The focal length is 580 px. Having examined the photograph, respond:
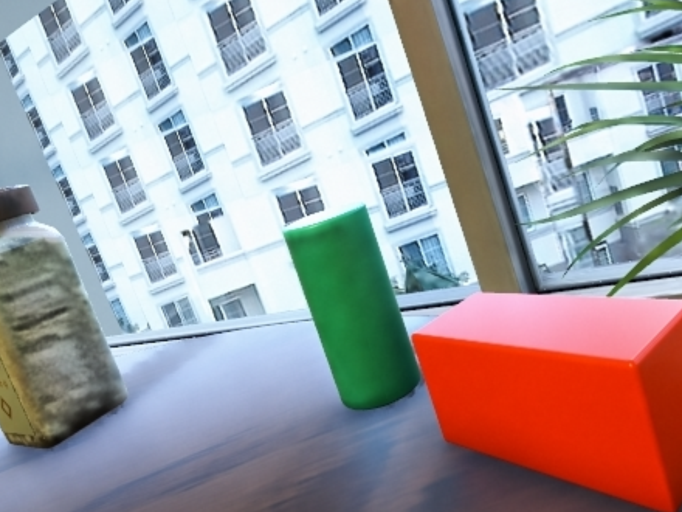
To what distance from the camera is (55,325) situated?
0.847ft

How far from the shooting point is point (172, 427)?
9.15 inches

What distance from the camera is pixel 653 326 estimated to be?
0.111m

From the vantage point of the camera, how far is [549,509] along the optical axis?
0.397ft

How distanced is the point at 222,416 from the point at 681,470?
6.33 inches

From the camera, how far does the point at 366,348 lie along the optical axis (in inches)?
7.20

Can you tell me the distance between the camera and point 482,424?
0.461 feet

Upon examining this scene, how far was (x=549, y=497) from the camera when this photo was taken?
0.124m

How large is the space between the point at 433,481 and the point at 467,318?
4.0 centimetres

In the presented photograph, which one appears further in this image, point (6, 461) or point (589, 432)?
point (6, 461)

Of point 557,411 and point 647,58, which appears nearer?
point 557,411

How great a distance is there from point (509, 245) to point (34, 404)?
1.696 feet

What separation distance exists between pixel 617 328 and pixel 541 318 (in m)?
0.019

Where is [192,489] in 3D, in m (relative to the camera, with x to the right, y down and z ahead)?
(-0.044, 0.069, 0.181)

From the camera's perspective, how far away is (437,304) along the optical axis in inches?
30.48

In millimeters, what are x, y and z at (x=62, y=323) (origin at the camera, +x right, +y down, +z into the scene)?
(-121, 29, 261)

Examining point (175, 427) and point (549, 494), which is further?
point (175, 427)
